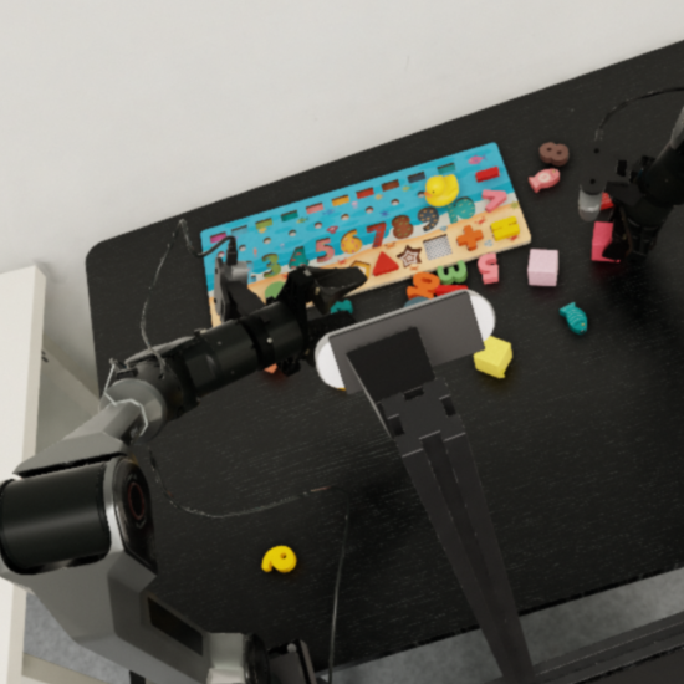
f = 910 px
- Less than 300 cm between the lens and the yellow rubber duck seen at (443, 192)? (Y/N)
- Y
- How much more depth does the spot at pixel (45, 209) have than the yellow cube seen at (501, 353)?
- 23.4 cm
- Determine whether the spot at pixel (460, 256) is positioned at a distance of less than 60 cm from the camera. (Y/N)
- N
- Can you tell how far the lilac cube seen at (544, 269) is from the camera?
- 113.6 cm
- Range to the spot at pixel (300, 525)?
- 108.2 cm
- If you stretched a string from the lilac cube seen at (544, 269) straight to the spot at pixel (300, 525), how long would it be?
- 43.6 cm
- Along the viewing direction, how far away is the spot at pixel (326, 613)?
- 102.3 cm
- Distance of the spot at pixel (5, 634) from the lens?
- 107.0 cm
